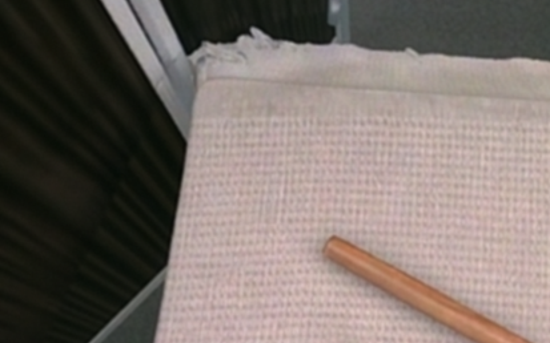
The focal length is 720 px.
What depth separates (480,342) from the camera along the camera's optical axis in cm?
68.5

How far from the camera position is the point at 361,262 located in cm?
72.3

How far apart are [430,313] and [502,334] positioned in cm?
7.3

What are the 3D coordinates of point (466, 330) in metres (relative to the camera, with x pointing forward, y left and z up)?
(0.687, -0.190, -0.160)

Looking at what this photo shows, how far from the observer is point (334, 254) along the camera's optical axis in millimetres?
733

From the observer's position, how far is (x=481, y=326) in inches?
26.89

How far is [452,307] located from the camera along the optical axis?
69.4 cm

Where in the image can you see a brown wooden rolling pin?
(486, 330)

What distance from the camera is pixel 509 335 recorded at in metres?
0.678

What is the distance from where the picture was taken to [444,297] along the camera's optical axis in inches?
27.63

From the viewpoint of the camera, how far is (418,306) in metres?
0.704

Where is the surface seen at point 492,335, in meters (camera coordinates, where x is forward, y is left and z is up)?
(0.678, -0.213, -0.164)
